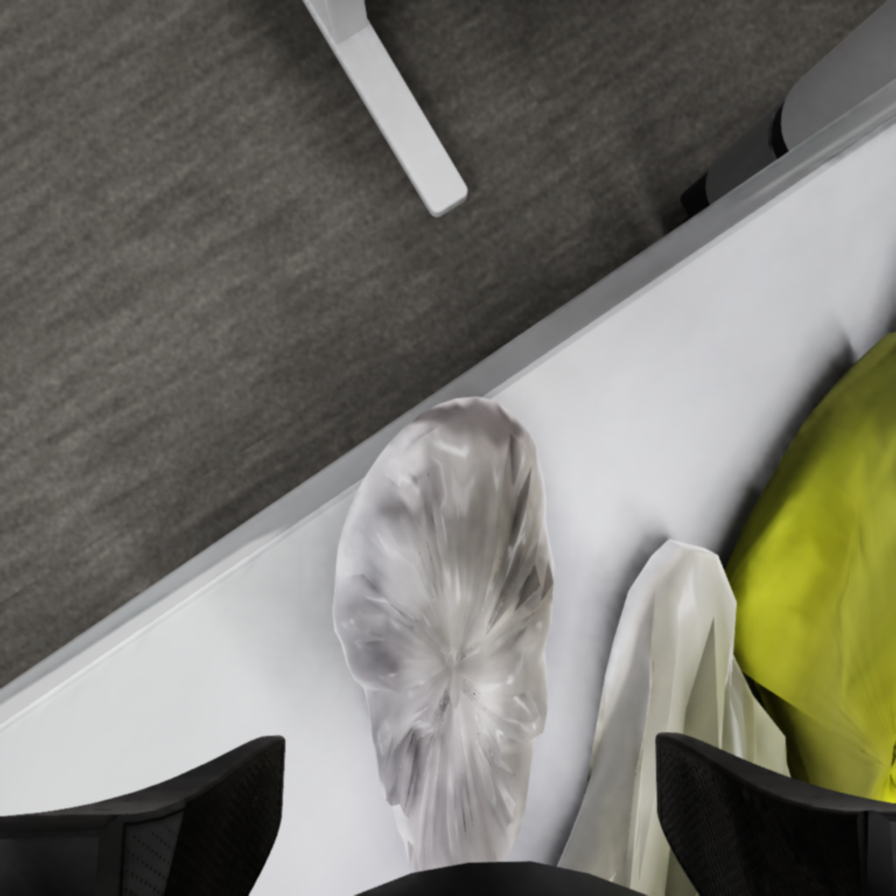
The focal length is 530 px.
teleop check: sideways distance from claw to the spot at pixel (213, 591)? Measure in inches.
4.3 in to the left, roughly.

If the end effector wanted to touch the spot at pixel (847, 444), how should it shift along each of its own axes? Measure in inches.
The hand-frame displacement from the fingertips to the spot at pixel (847, 444) is 5.8 in to the right, 3.6 in up and 2.4 in forward.

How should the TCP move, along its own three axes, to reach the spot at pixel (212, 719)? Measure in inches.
Move the gripper 4.4 in to the left, 1.0 in down and 4.3 in forward.

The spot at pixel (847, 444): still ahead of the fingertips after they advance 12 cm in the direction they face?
No

